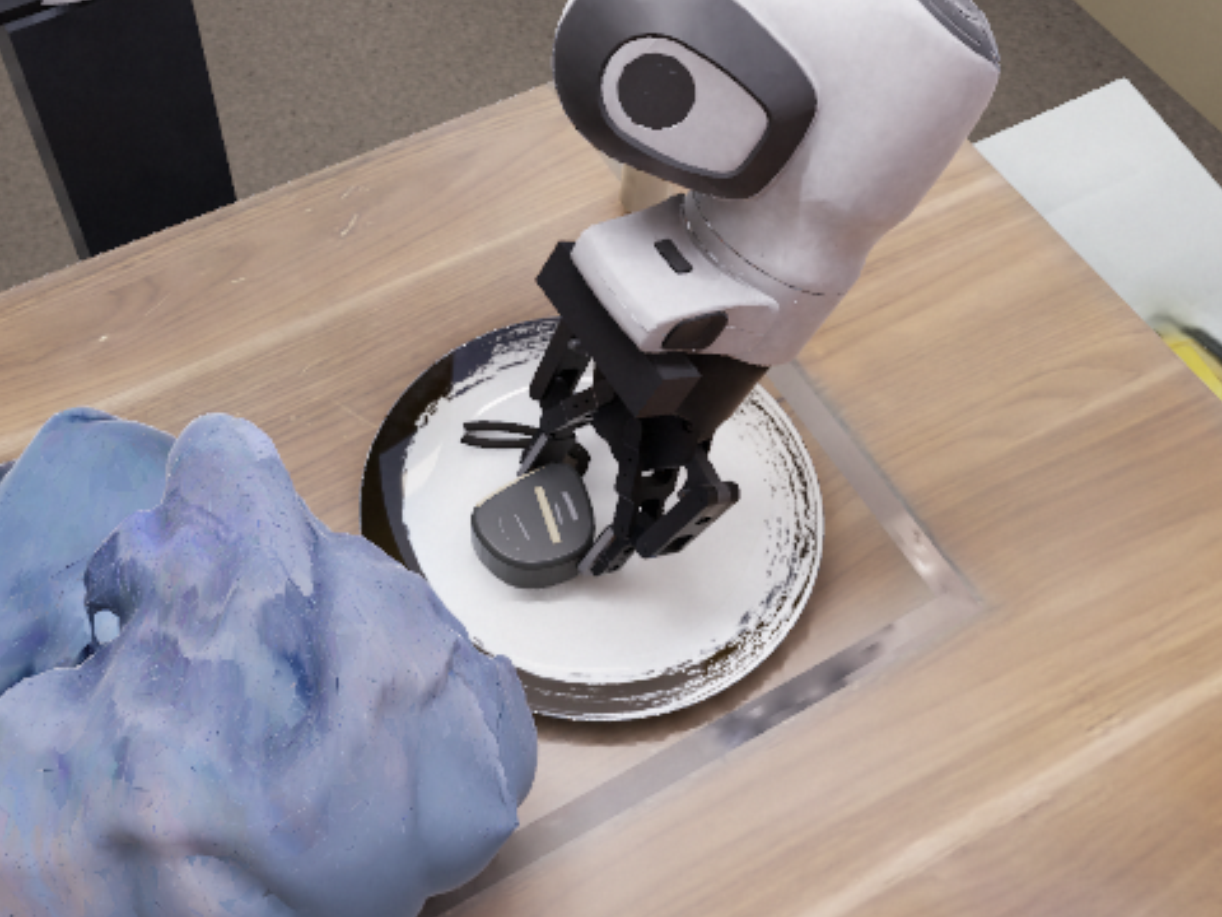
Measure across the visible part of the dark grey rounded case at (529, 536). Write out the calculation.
Physical size: about 7.0 cm
Edge pixels: (481, 565), (590, 500)
Apparent size = sqrt((590 - 481)^2 + (565 - 500)^2) = 127 px
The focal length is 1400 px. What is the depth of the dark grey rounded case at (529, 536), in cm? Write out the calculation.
Depth = focal length * physical size / apparent size = 1400 * 7.0 / 127 = 77.2 cm
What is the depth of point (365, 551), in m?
0.621
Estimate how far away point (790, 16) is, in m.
0.562
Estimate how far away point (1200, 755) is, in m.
0.727
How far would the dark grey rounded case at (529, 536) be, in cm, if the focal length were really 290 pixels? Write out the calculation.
Depth = focal length * physical size / apparent size = 290 * 7.0 / 127 = 16.0 cm
